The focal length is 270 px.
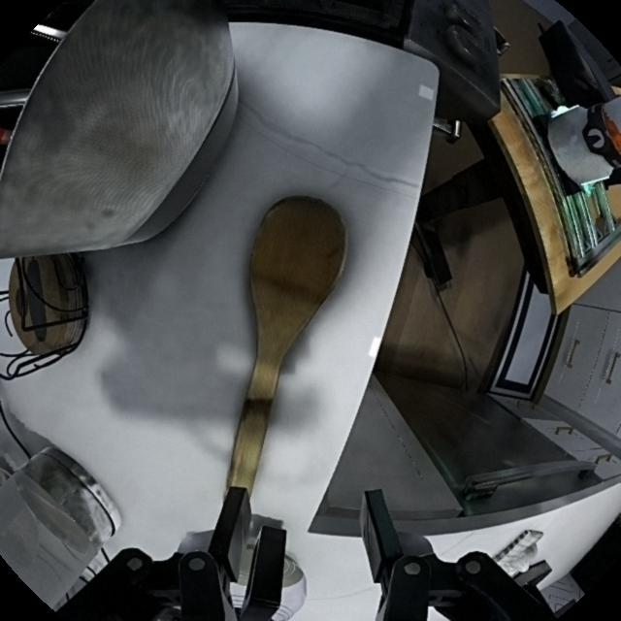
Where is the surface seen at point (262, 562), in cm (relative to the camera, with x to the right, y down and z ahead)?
(-4.3, 22.5, 16.7)

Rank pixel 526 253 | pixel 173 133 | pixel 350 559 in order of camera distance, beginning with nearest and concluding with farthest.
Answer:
1. pixel 173 133
2. pixel 350 559
3. pixel 526 253

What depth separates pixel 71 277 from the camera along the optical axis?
0.166 metres

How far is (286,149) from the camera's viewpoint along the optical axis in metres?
0.179

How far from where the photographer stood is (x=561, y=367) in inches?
39.27

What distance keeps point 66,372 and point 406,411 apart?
757 millimetres

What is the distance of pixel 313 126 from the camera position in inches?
6.94

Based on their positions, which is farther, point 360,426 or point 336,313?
point 360,426

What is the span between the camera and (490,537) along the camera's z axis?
24.8 centimetres

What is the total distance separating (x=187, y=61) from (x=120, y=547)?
0.586 metres

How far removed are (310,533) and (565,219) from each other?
678 millimetres

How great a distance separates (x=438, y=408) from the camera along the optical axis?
0.770 meters

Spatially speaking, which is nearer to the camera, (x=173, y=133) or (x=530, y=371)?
(x=173, y=133)

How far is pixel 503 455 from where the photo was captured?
0.511 m

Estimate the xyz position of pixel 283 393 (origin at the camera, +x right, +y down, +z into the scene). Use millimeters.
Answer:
(-21, 64, 204)

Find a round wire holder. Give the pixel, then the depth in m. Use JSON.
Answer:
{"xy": [85, 309], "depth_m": 0.180}

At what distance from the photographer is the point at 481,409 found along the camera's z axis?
83.9 cm

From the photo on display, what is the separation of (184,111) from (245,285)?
0.124m

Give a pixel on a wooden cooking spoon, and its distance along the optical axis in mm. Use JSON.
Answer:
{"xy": [309, 231], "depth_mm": 180}
